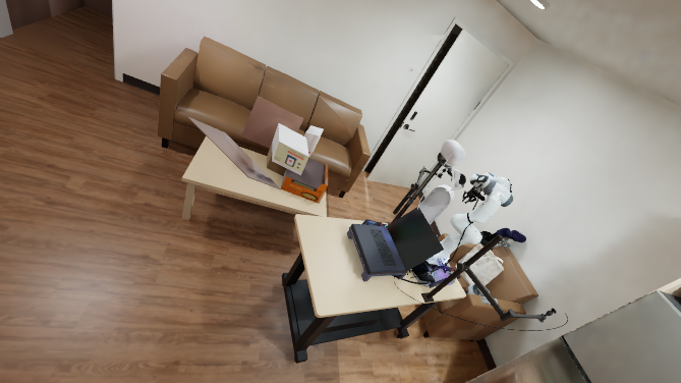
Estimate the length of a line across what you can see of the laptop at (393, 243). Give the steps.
Actual size ≈ 49.2 cm
Opposite edges: (359, 253), (434, 233)
Size in the image = √((434 − 359)² + (253 − 233)²) = 78 px
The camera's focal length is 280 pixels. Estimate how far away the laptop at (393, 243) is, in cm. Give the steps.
Distance from the camera = focal length × actual size / size in the image = 280 × 49.2 / 78 = 176.6 cm
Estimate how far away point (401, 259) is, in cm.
178.0
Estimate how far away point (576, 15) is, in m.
1.77
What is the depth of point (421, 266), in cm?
193.2
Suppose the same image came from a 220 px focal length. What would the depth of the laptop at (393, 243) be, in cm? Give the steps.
Distance from the camera = focal length × actual size / size in the image = 220 × 49.2 / 78 = 138.8 cm
